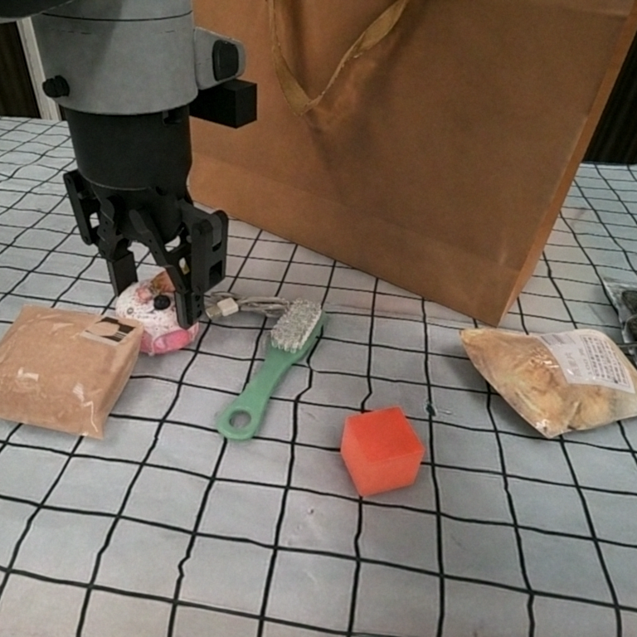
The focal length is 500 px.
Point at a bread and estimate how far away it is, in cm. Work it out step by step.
Location: (605, 386)
Edges: (563, 432), (565, 331)
Size in the image = √((565 − 563)² + (432 − 331)²) = 101 px
Physical size ≈ 7.4 cm
Depth = focal length × physical size ÷ size in the image = 500 × 7.4 ÷ 101 = 36.6 cm
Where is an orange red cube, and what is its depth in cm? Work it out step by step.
Location: (391, 448)
Edges: (372, 411), (392, 489)
Size in the image = √((392 − 372)² + (489 − 411)²) = 81 px
Physical size ≈ 5.1 cm
Depth = focal length × physical size ÷ size in the image = 500 × 5.1 ÷ 81 = 31.5 cm
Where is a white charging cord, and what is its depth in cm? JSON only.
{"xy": [218, 310], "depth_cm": 44.7}
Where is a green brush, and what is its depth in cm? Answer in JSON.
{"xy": [303, 333], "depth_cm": 41.4}
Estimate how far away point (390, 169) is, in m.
0.46
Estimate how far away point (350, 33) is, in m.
0.41
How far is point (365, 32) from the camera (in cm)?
38.8
